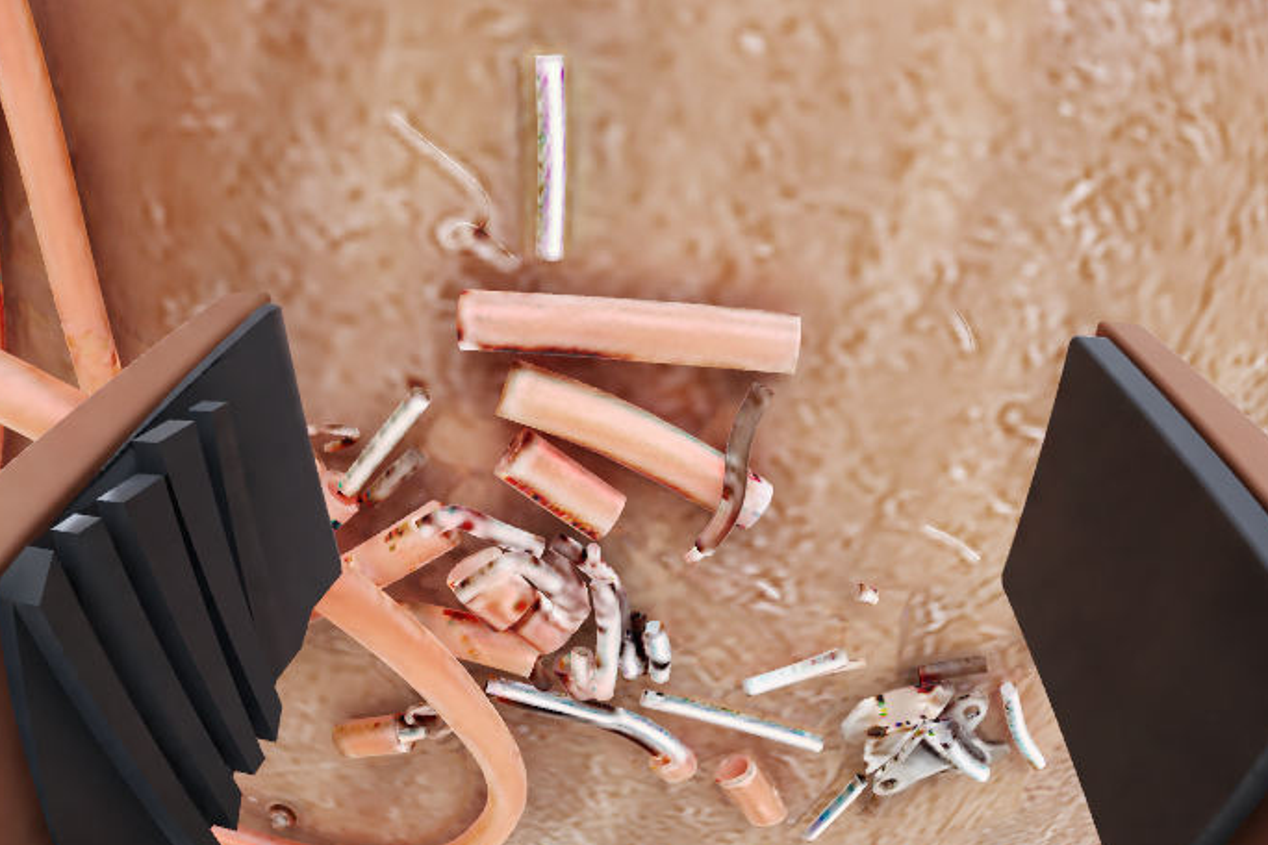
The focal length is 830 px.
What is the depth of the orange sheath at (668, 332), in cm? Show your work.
Physical size ≈ 4.3 cm
Opposite edges: (456, 317), (798, 342)
Size in the image = √((798 − 456)² + (342 − 317)²) = 343 px
Distance from the camera = focal length × physical size ÷ size in the image = 830 × 4.3 ÷ 343 = 10.4 cm
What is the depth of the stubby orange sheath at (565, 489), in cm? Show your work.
Physical size ≈ 1.9 cm
Opposite edges: (506, 448), (614, 522)
Size in the image = √((614 − 506)² + (522 − 448)²) = 131 px
Distance from the camera = focal length × physical size ÷ size in the image = 830 × 1.9 ÷ 131 = 12.0 cm
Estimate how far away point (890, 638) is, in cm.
13.6
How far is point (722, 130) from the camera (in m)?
0.095
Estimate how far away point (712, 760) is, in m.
0.155
